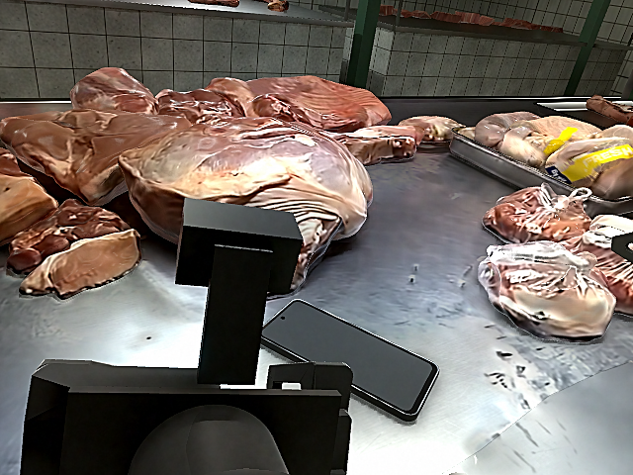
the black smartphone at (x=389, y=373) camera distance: 0.437m
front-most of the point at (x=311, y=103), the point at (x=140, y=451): The point at (x=140, y=451)
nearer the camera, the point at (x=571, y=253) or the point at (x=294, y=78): The point at (x=571, y=253)
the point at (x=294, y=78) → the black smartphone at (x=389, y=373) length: 0.879m
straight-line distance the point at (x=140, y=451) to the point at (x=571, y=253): 0.479m
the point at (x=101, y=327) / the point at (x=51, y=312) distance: 0.054m
